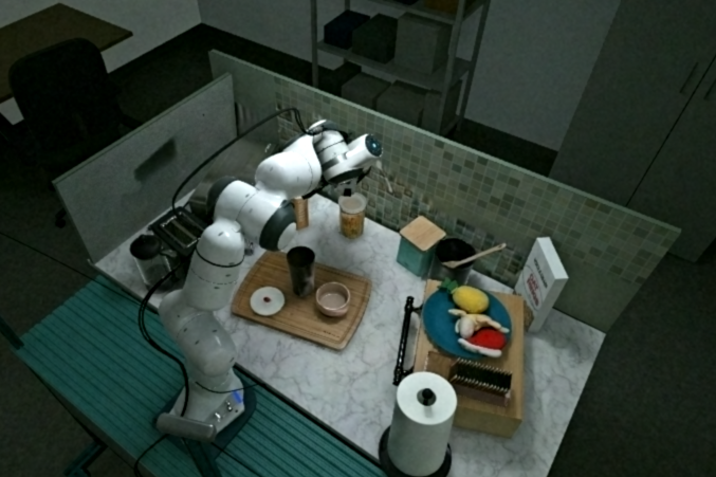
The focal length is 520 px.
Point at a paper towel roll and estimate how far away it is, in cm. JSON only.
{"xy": [410, 437], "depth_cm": 122.4}
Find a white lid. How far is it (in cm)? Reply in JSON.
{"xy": [261, 304], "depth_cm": 170.5}
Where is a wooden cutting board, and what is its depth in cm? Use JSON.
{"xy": [299, 319], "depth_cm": 167.5}
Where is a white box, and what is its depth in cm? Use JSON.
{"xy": [538, 271], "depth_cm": 154.9}
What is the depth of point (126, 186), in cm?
179.4
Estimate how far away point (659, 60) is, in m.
2.38
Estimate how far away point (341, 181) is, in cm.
143.8
